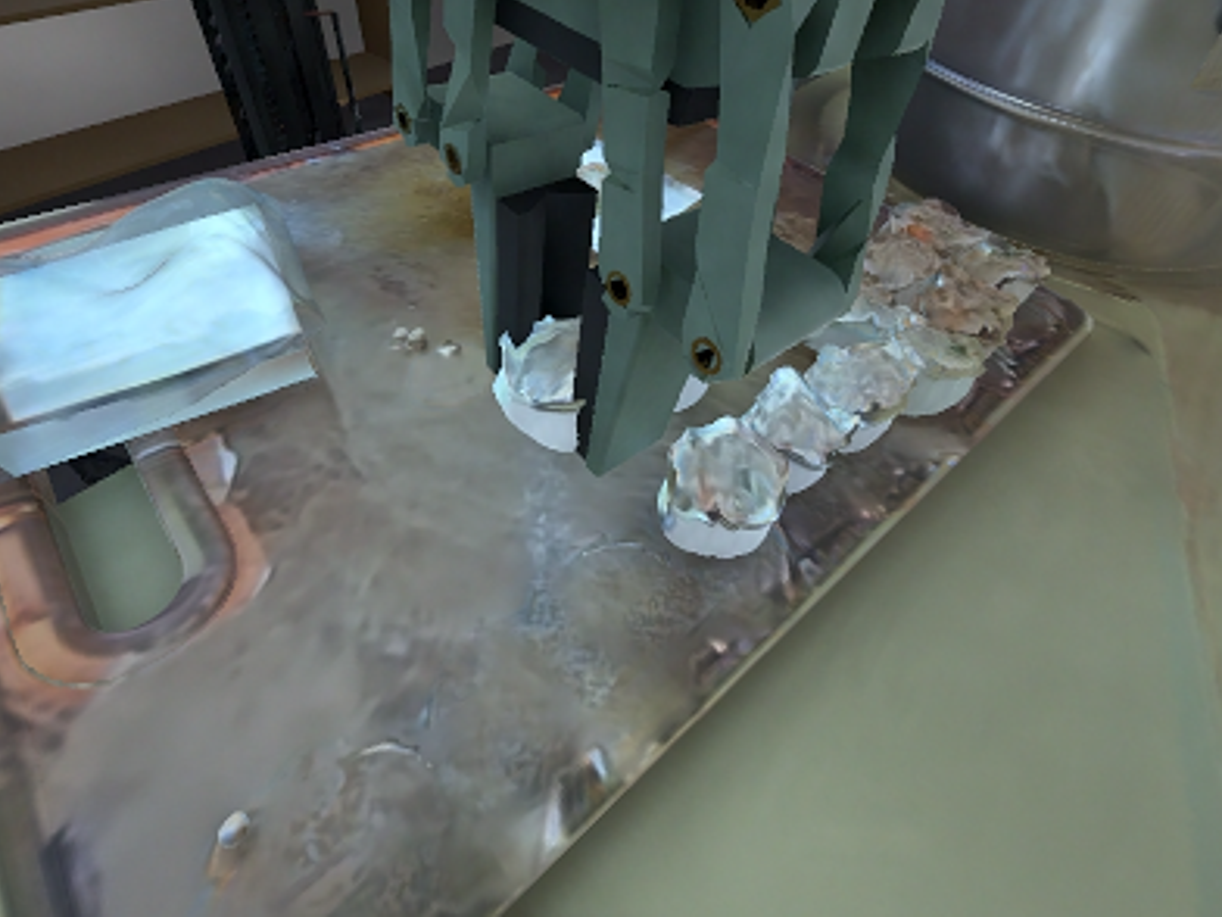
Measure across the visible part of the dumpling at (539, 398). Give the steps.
True span ≈ 3.0 cm
Edges: (533, 324), (543, 445)
Span in pixels = √((543 − 533)² + (445 − 324)²) = 121 px
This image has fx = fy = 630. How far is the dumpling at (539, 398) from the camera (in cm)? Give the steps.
Depth = focal length × true span / span in pixels = 630 × 3.0 / 121 = 15.6 cm
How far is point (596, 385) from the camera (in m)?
0.131
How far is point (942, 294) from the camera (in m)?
0.237
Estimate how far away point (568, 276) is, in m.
0.150
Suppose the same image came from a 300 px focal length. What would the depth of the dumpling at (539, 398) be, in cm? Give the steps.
Depth = focal length × true span / span in pixels = 300 × 3.0 / 121 = 7.4 cm
